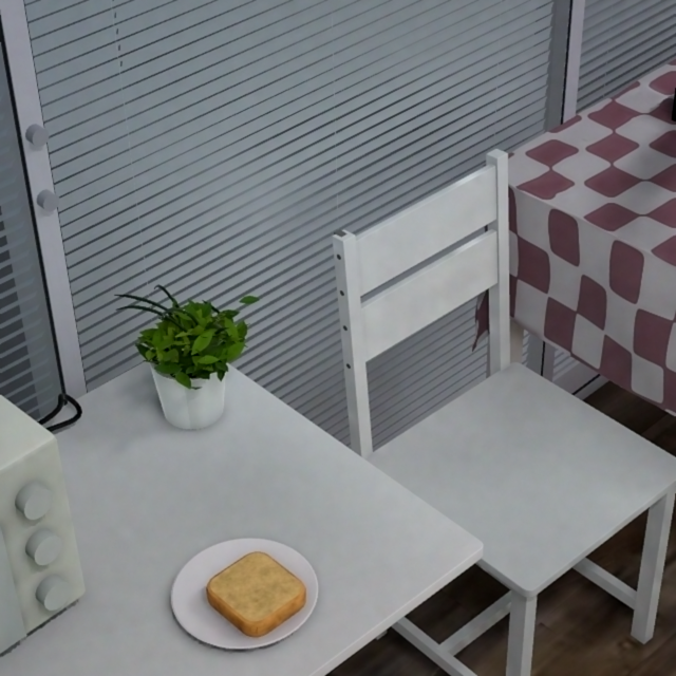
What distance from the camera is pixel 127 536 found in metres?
1.883

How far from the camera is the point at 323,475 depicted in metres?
1.962

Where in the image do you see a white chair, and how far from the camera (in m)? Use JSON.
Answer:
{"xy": [518, 481], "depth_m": 2.434}

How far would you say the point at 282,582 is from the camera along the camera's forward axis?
1.770 meters

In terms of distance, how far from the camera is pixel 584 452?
97.81 inches

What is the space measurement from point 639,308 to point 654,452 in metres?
0.253

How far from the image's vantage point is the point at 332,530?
1881 mm

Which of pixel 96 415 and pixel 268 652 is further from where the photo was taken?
pixel 96 415

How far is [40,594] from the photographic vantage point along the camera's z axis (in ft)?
5.565

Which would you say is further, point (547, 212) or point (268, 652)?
point (547, 212)

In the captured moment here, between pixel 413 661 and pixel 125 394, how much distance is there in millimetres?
888

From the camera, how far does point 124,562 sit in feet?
6.061

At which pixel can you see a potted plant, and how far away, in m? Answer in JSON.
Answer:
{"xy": [189, 353], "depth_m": 1.962}

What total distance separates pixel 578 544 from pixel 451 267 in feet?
1.628

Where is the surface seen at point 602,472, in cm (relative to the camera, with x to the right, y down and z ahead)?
(43.7, 22.3, 244.5)

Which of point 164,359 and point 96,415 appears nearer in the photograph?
point 164,359

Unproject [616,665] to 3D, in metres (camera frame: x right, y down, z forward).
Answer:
(0.502, 0.591, 2.666)

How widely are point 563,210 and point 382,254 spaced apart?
13.94 inches

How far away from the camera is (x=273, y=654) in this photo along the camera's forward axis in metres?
1.725
